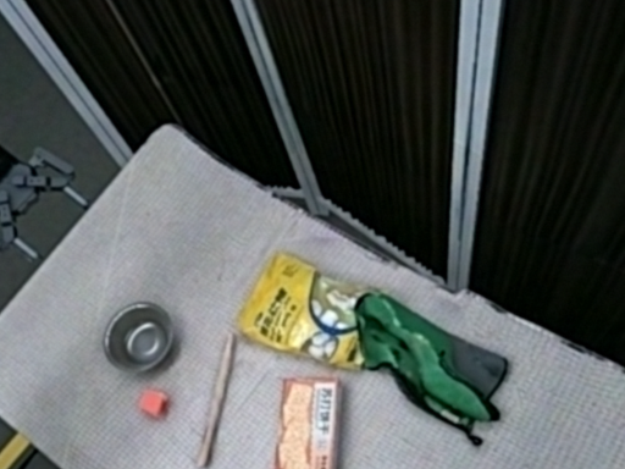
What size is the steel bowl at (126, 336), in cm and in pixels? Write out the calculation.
Physical span ~ 13.3 cm
Edges: (111, 363), (164, 310)
Span in the image = sqrt((164 - 111)**2 + (363 - 310)**2) = 75 px
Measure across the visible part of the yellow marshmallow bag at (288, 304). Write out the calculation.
Physical span ~ 20.9 cm
Edges: (252, 292), (356, 327)
Span in the image = sqrt((356 - 252)**2 + (327 - 292)**2) = 110 px
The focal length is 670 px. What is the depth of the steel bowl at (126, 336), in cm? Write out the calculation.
Depth = focal length * physical span / span in the image = 670 * 13.3 / 75 = 118.8 cm
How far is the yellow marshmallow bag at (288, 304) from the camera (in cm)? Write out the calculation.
Depth = focal length * physical span / span in the image = 670 * 20.9 / 110 = 127.3 cm
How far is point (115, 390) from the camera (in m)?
1.232
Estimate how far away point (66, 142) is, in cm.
244.0
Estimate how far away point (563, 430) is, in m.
1.081
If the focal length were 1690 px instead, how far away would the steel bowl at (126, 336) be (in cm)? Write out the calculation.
Depth = focal length * physical span / span in the image = 1690 * 13.3 / 75 = 299.7 cm
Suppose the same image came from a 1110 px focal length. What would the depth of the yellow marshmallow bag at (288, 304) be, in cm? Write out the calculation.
Depth = focal length * physical span / span in the image = 1110 * 20.9 / 110 = 210.9 cm
